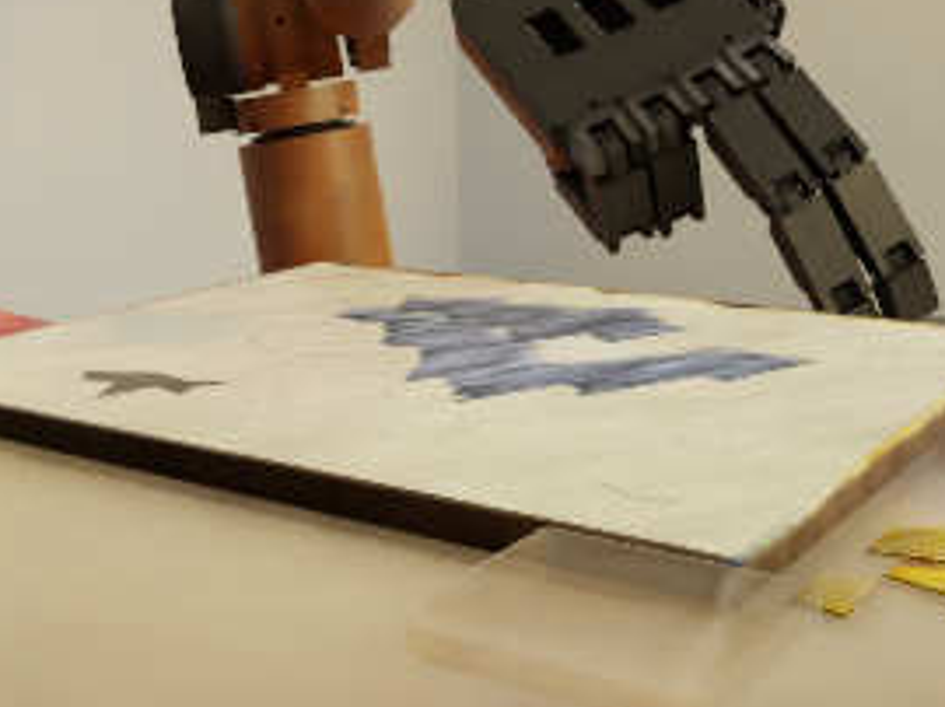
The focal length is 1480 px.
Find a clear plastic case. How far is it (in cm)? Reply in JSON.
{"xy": [540, 638], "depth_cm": 21.8}
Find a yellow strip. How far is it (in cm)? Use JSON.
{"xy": [915, 568], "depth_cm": 26.4}
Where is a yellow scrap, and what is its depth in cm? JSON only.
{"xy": [943, 551], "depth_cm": 27.2}
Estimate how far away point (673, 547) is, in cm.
25.7
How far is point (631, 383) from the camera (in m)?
0.370
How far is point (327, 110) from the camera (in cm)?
112.6
